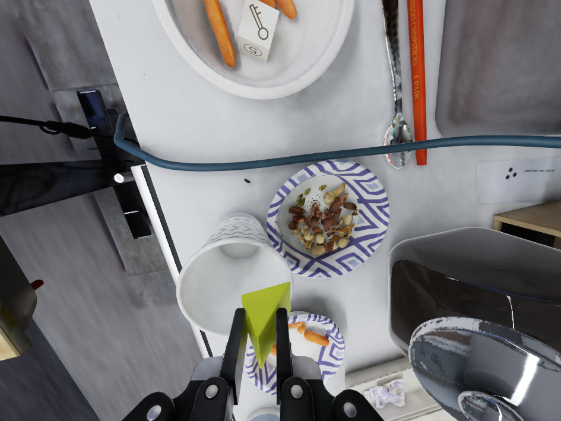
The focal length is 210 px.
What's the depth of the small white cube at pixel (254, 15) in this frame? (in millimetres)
180 millimetres

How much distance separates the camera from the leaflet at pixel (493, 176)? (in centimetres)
31.1 centimetres

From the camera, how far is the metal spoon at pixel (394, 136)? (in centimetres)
26.5 centimetres

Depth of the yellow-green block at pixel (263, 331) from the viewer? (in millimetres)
101 millimetres

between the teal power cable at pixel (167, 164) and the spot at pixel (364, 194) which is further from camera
the spot at pixel (364, 194)

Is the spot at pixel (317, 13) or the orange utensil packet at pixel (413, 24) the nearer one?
the spot at pixel (317, 13)

